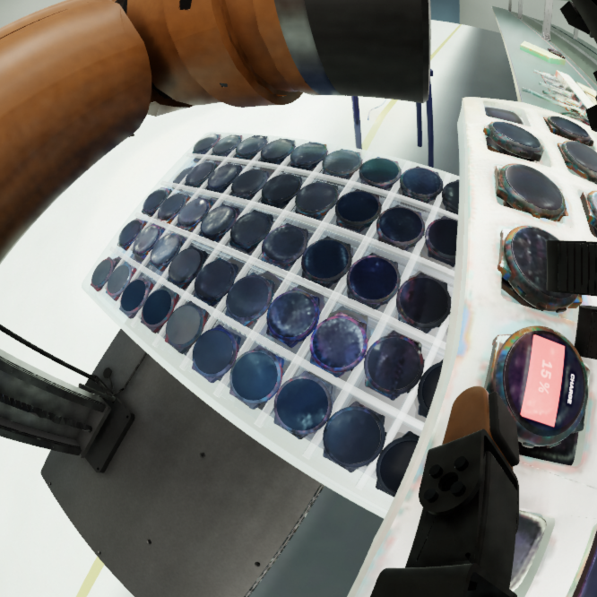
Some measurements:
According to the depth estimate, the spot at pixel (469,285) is 135 millimeters from the camera.
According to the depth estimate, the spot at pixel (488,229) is 150 millimeters from the camera.
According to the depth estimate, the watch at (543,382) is 94 millimeters from the camera.
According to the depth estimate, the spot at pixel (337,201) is 342 millimeters from the camera.
